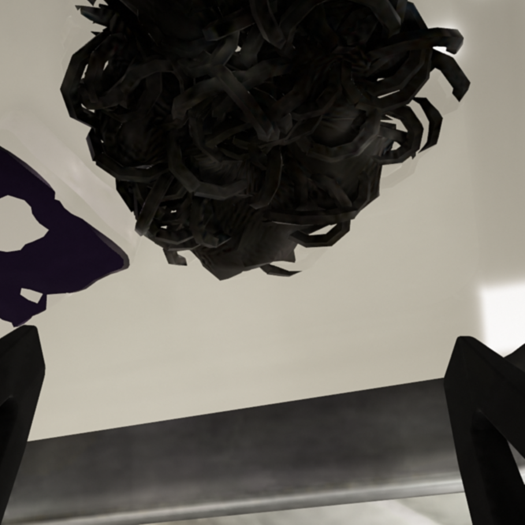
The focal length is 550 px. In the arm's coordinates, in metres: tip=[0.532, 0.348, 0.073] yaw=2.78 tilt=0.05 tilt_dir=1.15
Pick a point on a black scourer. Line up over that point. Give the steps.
Black scourer: pixel (321, 155)
Where the gripper would land: (249, 205)
Error right in the picture ~ 0.019 m
Error up in the picture ~ 0.019 m
Picture right, in the arm's axes = (cos(yaw), sin(yaw)) = (cos(2.78), sin(2.78)) = (-0.935, 0.354)
Picture up, in the arm's axes = (-sin(yaw), cos(yaw)) = (-0.354, -0.935)
Move = error right * picture right + error up * picture up = 0.019 * (-0.935, 0.354) + 0.019 * (-0.354, -0.935) = (-0.024, -0.011) m
Target = tip + move = (0.532, 0.348) + (-0.024, -0.011) = (0.508, 0.337) m
Distance to move = sqrt((-0.024)**2 + (-0.011)**2) = 0.026 m
Already lined up (within 0.02 m)? 0.026 >= 0.02, so no
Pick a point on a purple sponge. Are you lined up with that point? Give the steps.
Purple sponge: pixel (46, 271)
Where the gripper would land: (249, 205)
Error right in the picture ~ -0.073 m
Error up in the picture ~ -0.039 m
Picture right, in the arm's axes = (cos(yaw), sin(yaw)) = (cos(2.78), sin(2.78)) = (-0.935, 0.354)
Picture up, in the arm's axes = (-sin(yaw), cos(yaw)) = (-0.354, -0.935)
Move = error right * picture right + error up * picture up = -0.073 * (-0.935, 0.354) + (-0.039) * (-0.354, -0.935) = (0.082, 0.011) m
Target = tip + move = (0.532, 0.348) + (0.082, 0.011) = (0.614, 0.359) m
Distance to move = sqrt(0.082**2 + 0.011**2) = 0.083 m
Lined up (within 0.02 m)? 0.083 >= 0.02, so no
